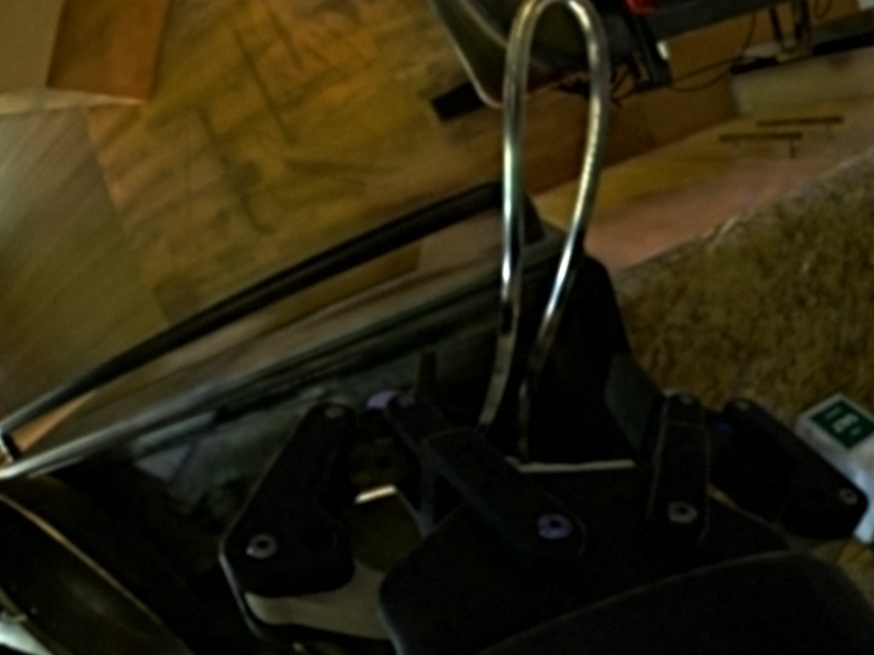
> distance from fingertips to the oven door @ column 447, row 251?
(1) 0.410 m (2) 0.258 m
2
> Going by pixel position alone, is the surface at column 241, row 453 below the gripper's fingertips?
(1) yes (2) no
1
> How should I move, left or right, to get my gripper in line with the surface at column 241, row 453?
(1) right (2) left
2
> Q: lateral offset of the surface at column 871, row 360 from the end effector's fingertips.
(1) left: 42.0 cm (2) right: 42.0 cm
2
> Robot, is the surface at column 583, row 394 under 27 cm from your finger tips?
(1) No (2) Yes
2
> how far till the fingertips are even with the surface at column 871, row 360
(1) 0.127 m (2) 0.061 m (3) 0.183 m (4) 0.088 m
1
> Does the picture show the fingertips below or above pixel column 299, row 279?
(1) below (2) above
1
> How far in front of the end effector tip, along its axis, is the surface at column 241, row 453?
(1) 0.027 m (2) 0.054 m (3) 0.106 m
3
